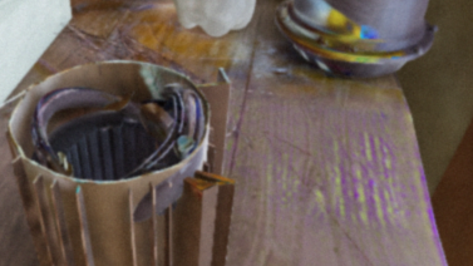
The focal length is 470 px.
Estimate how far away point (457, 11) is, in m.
1.126
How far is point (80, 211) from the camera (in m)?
0.226
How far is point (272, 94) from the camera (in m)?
0.530
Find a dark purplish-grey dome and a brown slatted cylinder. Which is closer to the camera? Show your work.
Dark purplish-grey dome: at (372, 19), depth ≈ 51.4 cm
Brown slatted cylinder: at (131, 122), depth ≈ 31.4 cm
Comparison: 31.4 < 51.4
Answer: brown slatted cylinder
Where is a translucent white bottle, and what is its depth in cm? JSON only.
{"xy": [215, 3], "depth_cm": 58.7}
